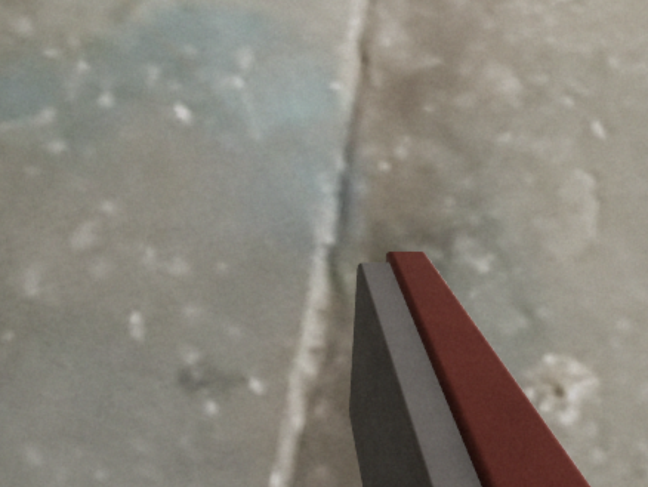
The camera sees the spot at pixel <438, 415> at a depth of 4 cm.
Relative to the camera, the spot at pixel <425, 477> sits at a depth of 4 cm.
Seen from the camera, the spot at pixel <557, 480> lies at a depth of 4 cm.
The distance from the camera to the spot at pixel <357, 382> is 7 cm.
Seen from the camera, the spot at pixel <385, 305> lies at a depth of 6 cm.
